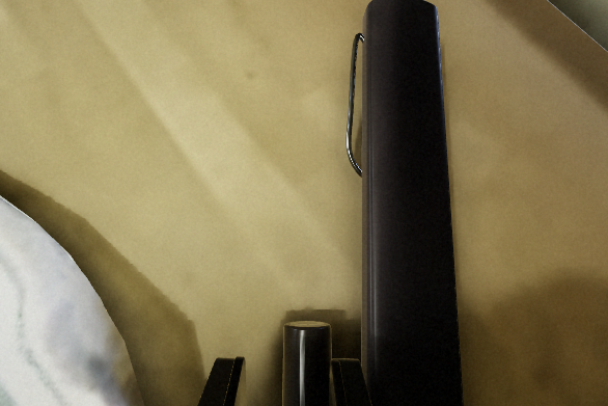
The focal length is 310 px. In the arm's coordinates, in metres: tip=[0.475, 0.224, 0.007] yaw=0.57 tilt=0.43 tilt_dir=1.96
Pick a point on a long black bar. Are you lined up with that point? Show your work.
Long black bar: pixel (394, 206)
Where the gripper would land: (286, 381)
Error right in the image ≈ 0.032 m
Error up in the image ≈ 0.047 m
Image right, in the arm's axes = (cos(yaw), sin(yaw)) = (cos(0.57), sin(0.57)) = (0.842, 0.540)
Image up, in the arm's axes = (-sin(yaw), cos(yaw)) = (-0.540, 0.842)
Move = error right · image right + error up · image up = 0.032 · (0.842, 0.540) + 0.047 · (-0.540, 0.842) = (0.002, 0.057) m
New position = tip + move = (0.475, 0.224) + (0.002, 0.057) = (0.477, 0.281) m
Length of the move = √(0.002² + 0.057²) = 0.057 m
Lined up (within 0.02 m)? 0.057 ≥ 0.02, so no
